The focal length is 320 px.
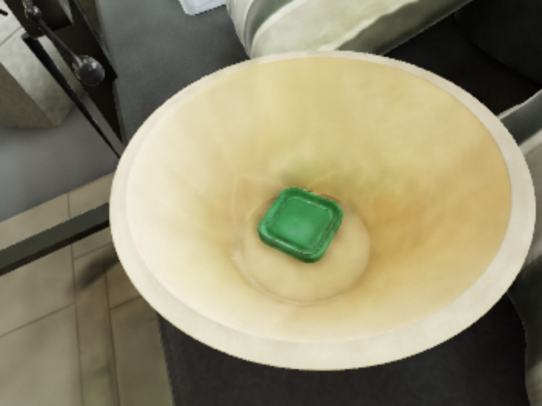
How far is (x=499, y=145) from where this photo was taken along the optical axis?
0.814 ft

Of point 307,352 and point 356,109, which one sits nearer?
point 307,352

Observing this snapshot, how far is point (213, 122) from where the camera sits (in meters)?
0.35

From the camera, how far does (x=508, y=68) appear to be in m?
0.51

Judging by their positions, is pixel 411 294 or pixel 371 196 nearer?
pixel 411 294

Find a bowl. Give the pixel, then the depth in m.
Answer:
[445, 237], 0.270 m

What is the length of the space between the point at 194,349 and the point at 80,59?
0.34 m

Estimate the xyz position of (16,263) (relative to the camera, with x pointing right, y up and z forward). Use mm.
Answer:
(-701, -167, 852)

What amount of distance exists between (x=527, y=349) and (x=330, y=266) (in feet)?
0.55

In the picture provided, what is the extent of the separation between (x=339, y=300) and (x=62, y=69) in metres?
1.55

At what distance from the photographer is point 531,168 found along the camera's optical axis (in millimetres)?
275

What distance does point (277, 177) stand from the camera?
0.41m

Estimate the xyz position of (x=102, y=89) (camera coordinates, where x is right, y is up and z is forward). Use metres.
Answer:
(-0.354, 0.235, 0.661)

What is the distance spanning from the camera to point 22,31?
116.4cm

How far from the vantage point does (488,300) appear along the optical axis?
0.18 m

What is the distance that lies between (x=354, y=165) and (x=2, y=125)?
167.7 centimetres

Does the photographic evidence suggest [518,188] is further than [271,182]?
No

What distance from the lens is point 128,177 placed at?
0.855 feet
